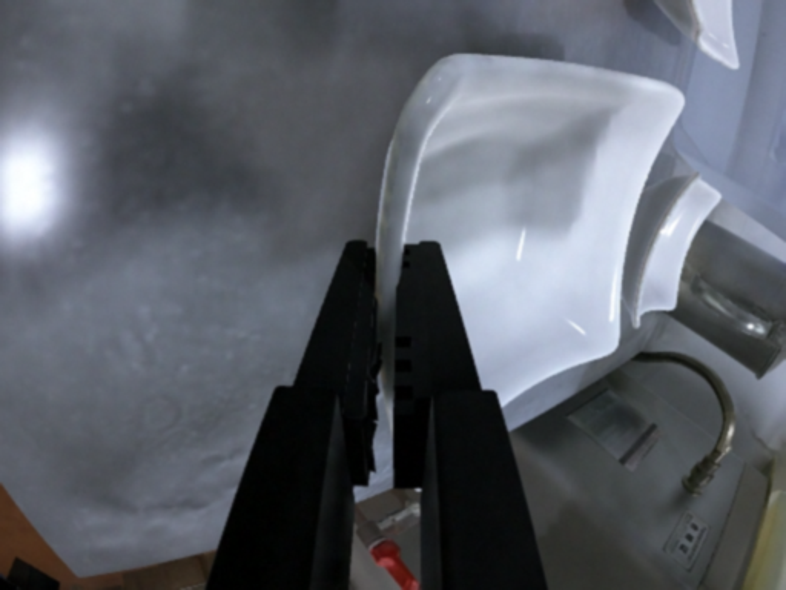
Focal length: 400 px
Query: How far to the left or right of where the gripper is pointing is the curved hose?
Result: Right by 308 mm.
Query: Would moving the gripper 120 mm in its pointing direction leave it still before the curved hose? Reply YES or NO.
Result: YES.
